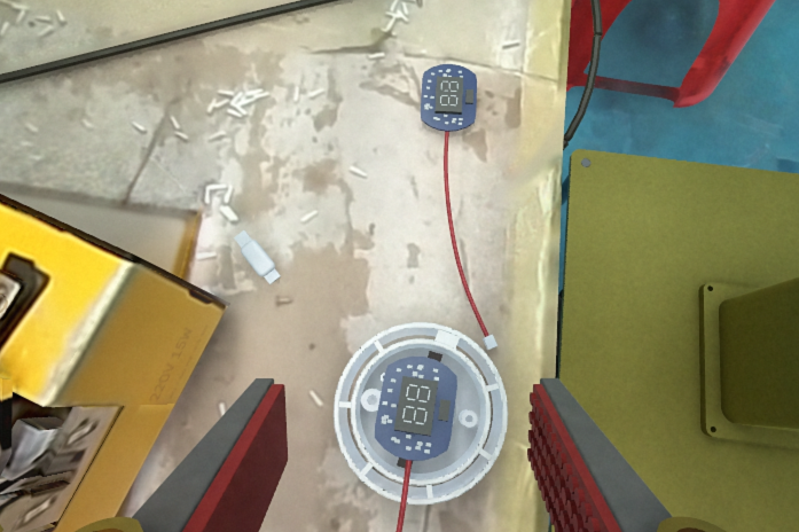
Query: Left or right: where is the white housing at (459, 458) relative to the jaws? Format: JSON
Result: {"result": "right"}
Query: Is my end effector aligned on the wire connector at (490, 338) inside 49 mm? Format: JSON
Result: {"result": true}
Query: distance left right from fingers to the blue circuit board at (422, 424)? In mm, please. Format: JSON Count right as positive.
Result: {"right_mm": 4}
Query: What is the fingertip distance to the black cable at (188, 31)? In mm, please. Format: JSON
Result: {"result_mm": 190}
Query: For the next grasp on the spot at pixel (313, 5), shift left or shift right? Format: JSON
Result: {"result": "left"}
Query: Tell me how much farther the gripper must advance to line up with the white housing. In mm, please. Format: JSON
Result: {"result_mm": 27}
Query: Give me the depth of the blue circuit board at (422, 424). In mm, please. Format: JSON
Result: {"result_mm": 160}
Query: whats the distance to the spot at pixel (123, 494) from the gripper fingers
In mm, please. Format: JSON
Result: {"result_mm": 107}
